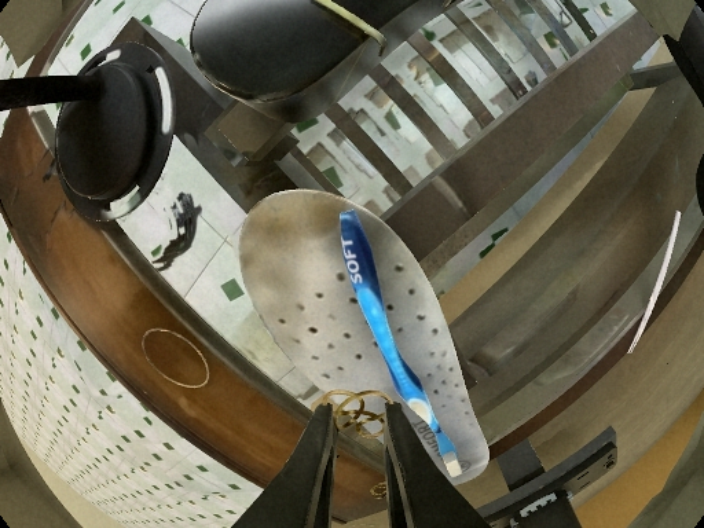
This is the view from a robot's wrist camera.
### Horizontally speaking, is the black phone stand at (99, 107) right of the tool tip?
no

### In the gripper frame, what is the left/right and up/down move toward the blue toothbrush at (351, 233)?
left: 0.3 cm, up: 4.9 cm

### How far does the hand need to go straight ahead to be even with the black phone stand at (99, 107)?
5.5 cm

### Report the distance the blue toothbrush at (351, 233) lies ahead of the fingertips along the gripper's heading.
4.3 cm

### camera image wise should i go up or down to be aiming at the black phone stand at (99, 107)
up

